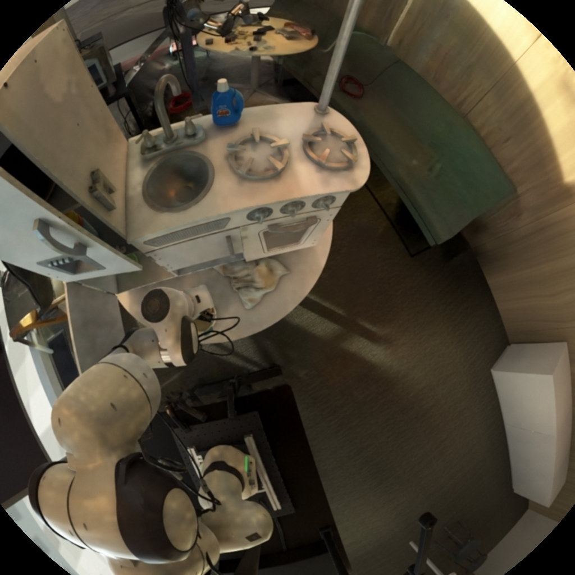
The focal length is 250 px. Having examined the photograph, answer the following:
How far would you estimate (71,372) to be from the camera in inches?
52.57

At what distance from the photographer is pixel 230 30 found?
0.926 meters

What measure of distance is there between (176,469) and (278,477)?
0.704 m

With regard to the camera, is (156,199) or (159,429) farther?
(159,429)

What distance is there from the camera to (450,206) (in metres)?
1.427

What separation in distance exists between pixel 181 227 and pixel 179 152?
0.190 m

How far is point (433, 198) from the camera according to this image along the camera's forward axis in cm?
137.5

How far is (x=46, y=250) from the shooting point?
0.925ft

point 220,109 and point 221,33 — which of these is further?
point 221,33

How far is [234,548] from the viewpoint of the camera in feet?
0.900

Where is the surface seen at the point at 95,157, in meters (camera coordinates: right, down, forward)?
(-0.342, -0.232, 0.305)

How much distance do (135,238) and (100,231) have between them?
7.79 inches

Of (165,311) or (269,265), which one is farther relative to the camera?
(269,265)

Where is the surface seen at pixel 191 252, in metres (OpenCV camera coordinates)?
(-0.248, -0.090, 0.602)

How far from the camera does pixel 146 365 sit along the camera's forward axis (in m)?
0.297

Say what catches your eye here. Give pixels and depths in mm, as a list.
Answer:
- white toy kitchen [265, 161]: 487 mm
- blue bottle [219, 109]: 436 mm
- chair [27, 286]: 753 mm
- sink basin [186, 187]: 521 mm

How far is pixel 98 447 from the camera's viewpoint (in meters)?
0.154

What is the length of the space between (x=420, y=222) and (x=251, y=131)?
4.780ft
